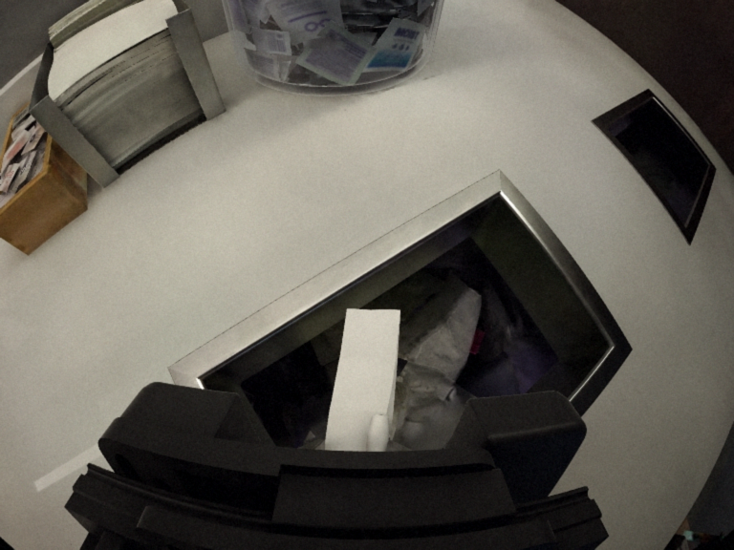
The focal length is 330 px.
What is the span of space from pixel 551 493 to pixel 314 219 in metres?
0.25

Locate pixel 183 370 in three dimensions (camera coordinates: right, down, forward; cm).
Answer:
(-11.6, 6.1, 18.0)

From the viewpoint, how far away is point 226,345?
18.8 cm

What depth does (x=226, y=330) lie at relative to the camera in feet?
0.63

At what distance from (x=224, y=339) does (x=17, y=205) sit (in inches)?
8.78

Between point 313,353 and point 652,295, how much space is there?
1.258 ft

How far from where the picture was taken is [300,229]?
22.0 cm

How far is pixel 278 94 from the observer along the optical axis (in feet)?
0.88

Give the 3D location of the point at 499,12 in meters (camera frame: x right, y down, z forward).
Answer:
(0.212, -0.419, 0.380)

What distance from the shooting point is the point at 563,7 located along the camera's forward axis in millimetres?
451

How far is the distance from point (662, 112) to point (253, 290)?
66.8cm

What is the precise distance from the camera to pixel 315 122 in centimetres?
25.6

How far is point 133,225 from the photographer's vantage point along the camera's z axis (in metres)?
0.21

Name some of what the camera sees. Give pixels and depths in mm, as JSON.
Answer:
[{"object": "metal napkin holder", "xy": [182, 31], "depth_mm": 166}, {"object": "white packet", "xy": [25, 135], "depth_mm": 173}]

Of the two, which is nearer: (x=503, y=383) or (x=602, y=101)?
(x=602, y=101)

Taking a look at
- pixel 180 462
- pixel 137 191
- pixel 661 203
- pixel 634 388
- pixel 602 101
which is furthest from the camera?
pixel 602 101

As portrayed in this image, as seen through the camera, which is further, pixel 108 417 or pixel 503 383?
pixel 503 383

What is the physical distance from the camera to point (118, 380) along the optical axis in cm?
17.4
